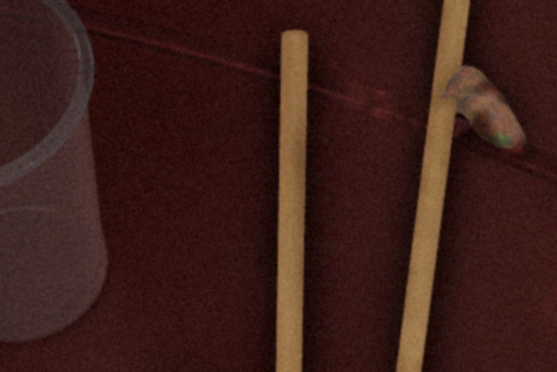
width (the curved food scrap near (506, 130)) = 0.4 in
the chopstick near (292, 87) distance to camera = 27.3 in
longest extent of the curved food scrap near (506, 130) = 1.0 in
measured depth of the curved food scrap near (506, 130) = 27.1 in
